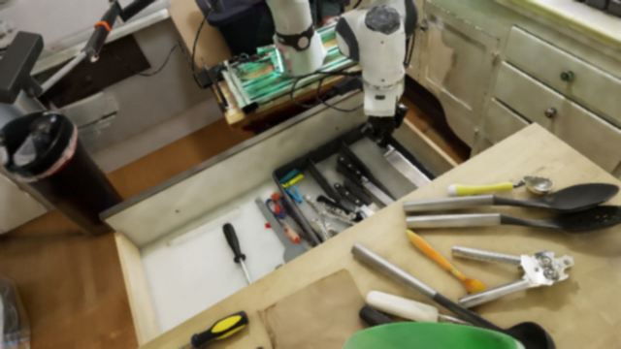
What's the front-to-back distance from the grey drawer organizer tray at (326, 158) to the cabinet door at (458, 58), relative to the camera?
about 16.9 in
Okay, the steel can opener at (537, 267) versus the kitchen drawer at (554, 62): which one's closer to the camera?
the steel can opener
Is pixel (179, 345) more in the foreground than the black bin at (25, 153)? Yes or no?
yes
